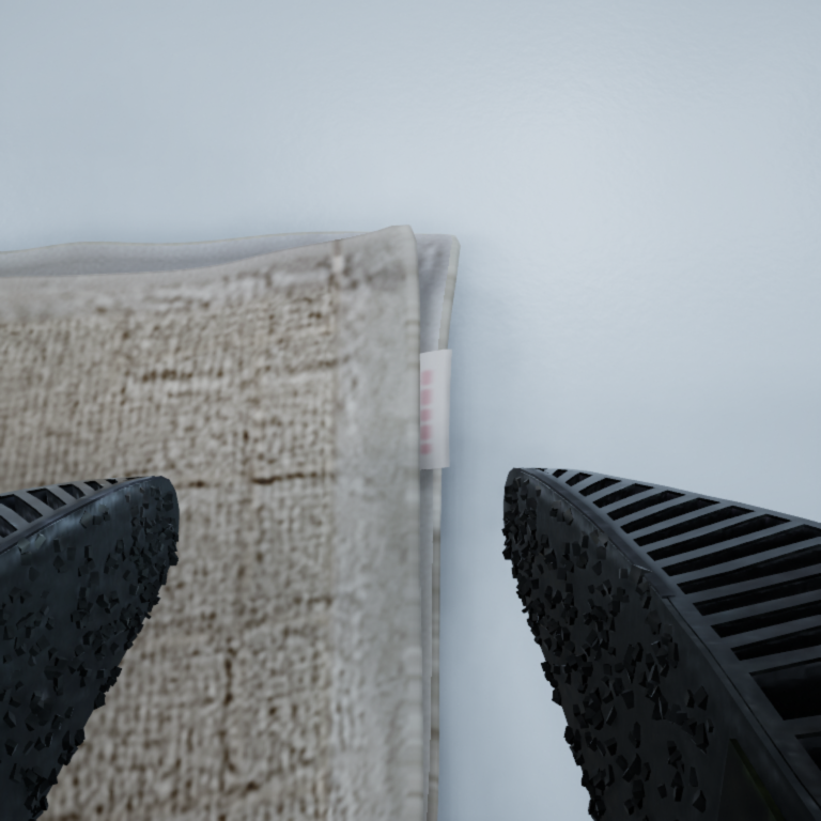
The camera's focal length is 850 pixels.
Prompt: I need to line up with point (64,78). How far sideways?
Response: left by 0.08 m

Prompt: I need to line up with point (550,56). How far sideways?
Response: right by 0.05 m

Prompt: I need to line up with point (676,399). How far sideways?
Response: right by 0.07 m

Prompt: Along the gripper's forward direction, how far do the fingertips have left to point (550,56)?
Response: 0.15 m

Prompt: Along the direction of approach, how far does point (64,78) lie ahead of the tips?
Response: 0.14 m

Prompt: I'd like to know the vertical offset, gripper frame, from my fingers' line to point (64,78).
Response: up by 0.07 m

